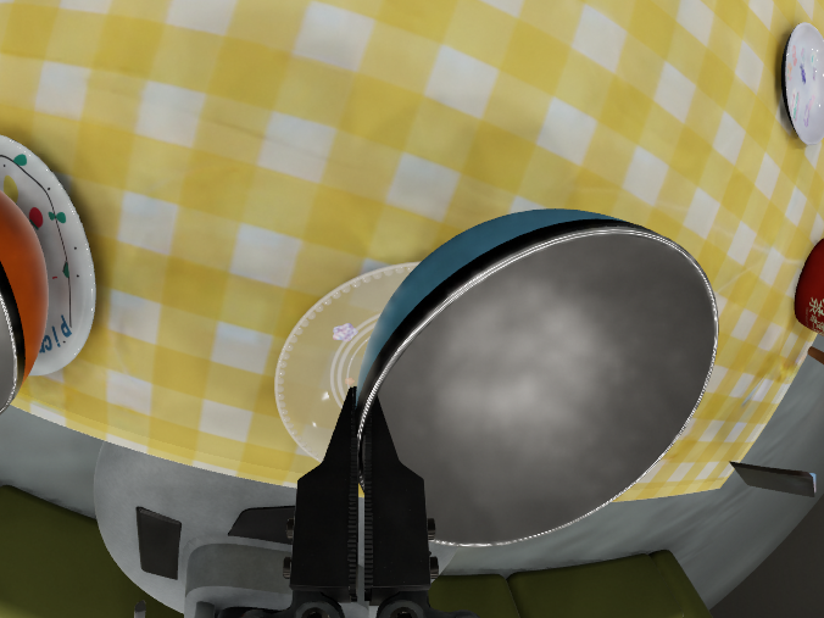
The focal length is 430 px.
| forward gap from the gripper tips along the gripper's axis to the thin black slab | 1.3 centimetres. |
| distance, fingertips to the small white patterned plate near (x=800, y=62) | 38.0 centimetres. |
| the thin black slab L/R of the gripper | Right. |
